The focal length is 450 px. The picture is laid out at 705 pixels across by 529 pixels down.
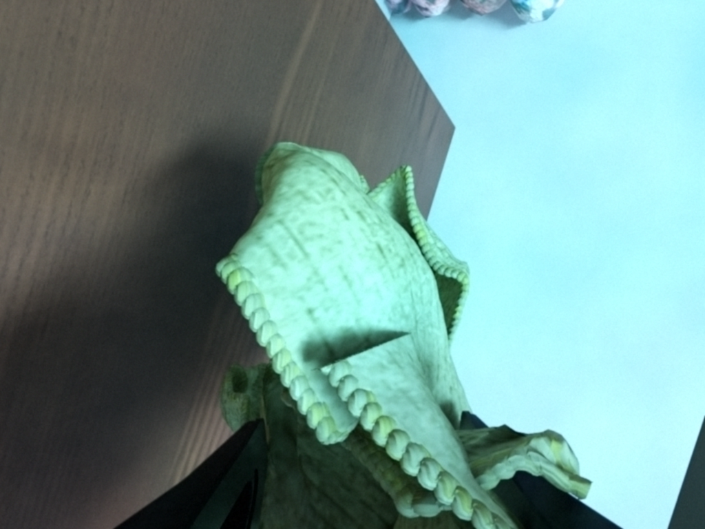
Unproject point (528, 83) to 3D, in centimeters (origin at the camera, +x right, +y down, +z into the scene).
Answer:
(21.8, -22.4, 55.8)

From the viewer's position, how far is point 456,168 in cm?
58.9

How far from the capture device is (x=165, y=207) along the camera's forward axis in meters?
0.235

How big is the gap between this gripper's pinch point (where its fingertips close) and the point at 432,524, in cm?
3.9

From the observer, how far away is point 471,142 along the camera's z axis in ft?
1.911

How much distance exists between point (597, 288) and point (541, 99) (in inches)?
9.33

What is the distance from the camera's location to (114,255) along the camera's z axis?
21.7 cm

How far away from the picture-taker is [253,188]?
0.288 meters

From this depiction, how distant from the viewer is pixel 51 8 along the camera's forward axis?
0.167 meters

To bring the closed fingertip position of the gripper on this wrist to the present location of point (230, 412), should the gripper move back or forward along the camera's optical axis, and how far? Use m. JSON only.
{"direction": "forward", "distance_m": 0.084}

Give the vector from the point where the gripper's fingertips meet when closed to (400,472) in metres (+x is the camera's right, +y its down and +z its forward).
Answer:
(0.006, -0.012, -0.046)

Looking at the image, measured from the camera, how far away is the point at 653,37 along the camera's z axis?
50.4 cm

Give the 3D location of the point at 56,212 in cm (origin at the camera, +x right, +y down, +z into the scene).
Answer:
(-12.4, -2.2, 18.9)

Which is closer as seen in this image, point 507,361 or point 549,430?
point 549,430

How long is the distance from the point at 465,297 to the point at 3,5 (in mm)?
191

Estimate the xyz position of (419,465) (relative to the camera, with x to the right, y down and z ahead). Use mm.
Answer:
(10, 29, 65)

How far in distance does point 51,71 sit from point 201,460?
10.22 inches

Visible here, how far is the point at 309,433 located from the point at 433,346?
0.143ft

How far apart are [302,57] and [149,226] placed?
0.150m

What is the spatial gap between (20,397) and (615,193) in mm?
555

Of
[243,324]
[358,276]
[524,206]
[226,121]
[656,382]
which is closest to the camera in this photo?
[358,276]

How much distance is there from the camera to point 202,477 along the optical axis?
0.088 meters

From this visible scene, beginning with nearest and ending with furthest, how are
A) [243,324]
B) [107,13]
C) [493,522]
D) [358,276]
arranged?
[493,522] → [358,276] → [107,13] → [243,324]

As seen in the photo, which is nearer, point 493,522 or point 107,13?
point 493,522

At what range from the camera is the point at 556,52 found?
0.547 meters

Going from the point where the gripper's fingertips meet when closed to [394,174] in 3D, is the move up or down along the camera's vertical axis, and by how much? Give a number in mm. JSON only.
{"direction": "up", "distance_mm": 85}

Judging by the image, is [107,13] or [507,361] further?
[507,361]
